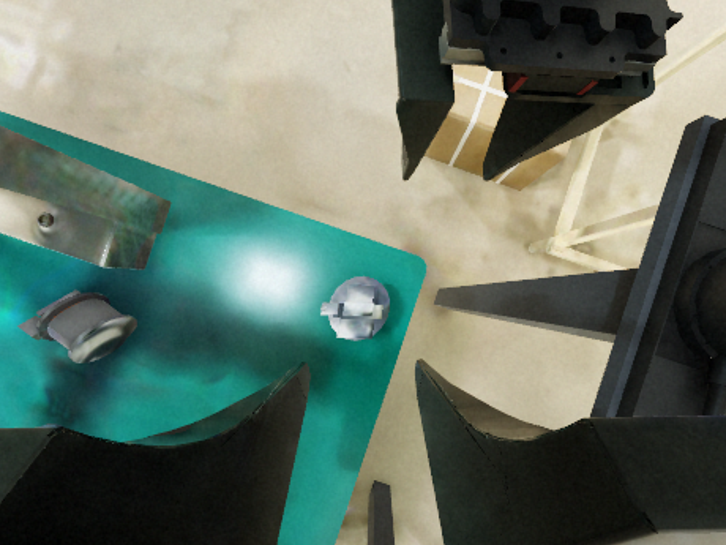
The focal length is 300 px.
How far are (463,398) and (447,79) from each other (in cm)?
11.2

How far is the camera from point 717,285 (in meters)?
0.145

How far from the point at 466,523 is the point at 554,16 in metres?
0.148

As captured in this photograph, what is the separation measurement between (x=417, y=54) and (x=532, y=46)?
38 millimetres

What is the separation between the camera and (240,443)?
76mm

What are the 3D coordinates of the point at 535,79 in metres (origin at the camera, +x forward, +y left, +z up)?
(0.108, -0.062, 0.066)

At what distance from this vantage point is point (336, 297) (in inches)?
6.44

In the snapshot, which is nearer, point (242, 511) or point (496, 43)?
point (242, 511)

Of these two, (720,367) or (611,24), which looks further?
(720,367)

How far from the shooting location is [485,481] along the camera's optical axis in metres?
0.059

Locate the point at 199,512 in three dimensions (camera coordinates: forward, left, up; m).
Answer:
(0.059, 0.032, -0.049)

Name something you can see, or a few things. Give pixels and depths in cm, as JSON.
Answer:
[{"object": "metallic spool", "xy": [357, 302], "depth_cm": 15.6}]

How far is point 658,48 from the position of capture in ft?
0.349

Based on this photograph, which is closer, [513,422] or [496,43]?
[513,422]

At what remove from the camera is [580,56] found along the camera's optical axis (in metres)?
0.102

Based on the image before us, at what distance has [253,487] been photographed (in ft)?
0.271

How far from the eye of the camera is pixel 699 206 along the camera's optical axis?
165 millimetres

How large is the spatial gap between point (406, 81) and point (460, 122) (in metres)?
0.736
